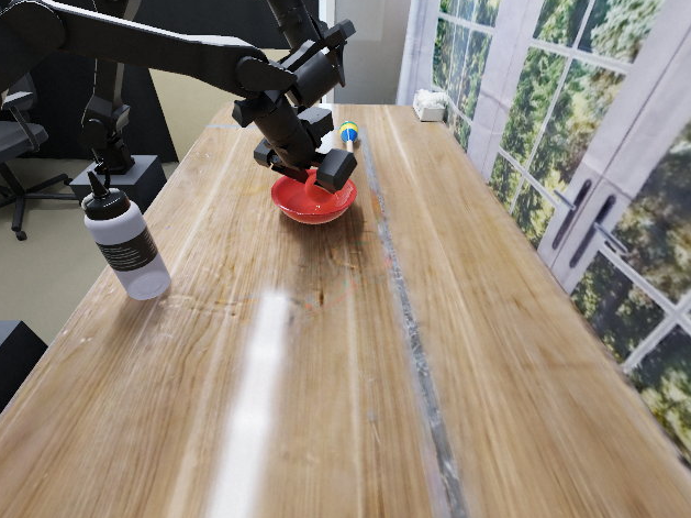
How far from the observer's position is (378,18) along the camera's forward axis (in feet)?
6.248

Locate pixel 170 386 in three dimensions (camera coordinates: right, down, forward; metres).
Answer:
(-0.209, 0.151, 0.396)

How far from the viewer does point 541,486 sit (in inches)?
13.46

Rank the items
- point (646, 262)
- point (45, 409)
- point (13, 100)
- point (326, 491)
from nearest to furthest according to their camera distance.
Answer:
point (326, 491) < point (45, 409) < point (646, 262) < point (13, 100)

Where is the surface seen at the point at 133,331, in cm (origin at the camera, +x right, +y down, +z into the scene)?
(-29.0, 9.7, 44.6)

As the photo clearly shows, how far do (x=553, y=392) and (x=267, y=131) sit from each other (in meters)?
0.494

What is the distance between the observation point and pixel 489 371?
42.7 cm

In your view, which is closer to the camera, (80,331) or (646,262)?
(646,262)

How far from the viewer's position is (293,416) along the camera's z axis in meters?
0.378

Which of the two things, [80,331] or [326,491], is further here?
[80,331]

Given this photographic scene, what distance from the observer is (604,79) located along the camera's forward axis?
1.429ft

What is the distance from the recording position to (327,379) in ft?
1.344

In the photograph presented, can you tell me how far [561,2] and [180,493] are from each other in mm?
821

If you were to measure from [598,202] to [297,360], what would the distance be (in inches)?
18.26

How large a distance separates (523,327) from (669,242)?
0.191m

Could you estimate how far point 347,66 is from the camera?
82.22 inches

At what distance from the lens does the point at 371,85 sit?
7.128 feet

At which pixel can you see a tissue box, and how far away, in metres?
(428, 114), 1.008 metres

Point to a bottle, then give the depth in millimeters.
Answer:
[123,234], 402 millimeters
